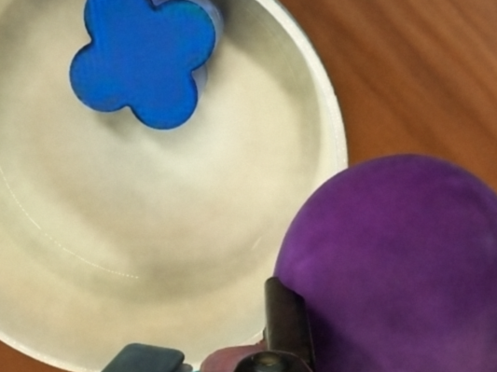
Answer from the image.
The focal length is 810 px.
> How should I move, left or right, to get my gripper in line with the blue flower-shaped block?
Left
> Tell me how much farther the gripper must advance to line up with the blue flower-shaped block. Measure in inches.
2.8 inches
